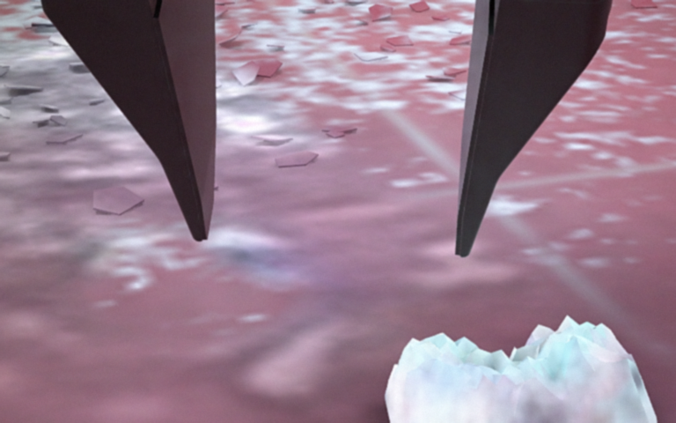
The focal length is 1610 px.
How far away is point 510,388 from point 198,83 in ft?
0.30

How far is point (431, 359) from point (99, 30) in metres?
0.10

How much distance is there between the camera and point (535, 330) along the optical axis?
0.38m

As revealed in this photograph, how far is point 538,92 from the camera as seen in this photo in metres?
0.31

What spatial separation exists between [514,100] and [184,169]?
7.2 cm

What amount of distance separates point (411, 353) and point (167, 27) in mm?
90

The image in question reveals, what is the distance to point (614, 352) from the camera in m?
0.36

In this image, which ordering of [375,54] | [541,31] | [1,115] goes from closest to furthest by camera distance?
[541,31], [1,115], [375,54]

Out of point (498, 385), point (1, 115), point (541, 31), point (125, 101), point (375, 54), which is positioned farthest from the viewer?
point (375, 54)

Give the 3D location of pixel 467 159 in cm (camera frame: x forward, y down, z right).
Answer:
(32.4, -1.0, 2.6)

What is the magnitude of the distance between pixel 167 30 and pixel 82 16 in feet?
0.06

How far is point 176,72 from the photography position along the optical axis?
0.32 metres

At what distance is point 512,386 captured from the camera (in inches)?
13.51

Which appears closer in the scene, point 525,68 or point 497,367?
point 525,68

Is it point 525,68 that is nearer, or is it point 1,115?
point 525,68

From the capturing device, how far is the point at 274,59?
2.061ft

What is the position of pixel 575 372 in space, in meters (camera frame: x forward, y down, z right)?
(0.346, 0.035, 0.051)

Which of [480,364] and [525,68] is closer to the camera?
[525,68]

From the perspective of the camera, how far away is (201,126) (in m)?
0.34

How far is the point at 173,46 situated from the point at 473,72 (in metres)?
0.06

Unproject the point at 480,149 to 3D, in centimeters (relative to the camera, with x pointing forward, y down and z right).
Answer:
(32.1, -1.2, 2.8)

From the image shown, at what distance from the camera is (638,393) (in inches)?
13.84

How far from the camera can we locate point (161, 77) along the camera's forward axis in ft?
1.02
